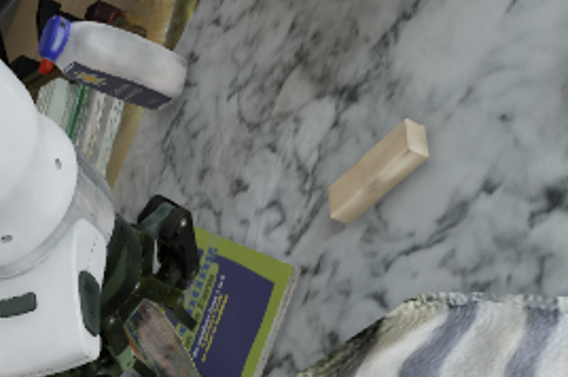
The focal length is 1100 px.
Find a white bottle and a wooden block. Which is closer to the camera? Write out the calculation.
White bottle: at (98, 64), depth: about 99.9 cm
Wooden block: at (391, 168), depth: about 65.5 cm
Compare the depths: 65.5 < 99.9
Closer to the camera: wooden block
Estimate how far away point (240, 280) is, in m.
0.802
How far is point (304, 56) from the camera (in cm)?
83.0
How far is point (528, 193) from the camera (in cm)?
55.9
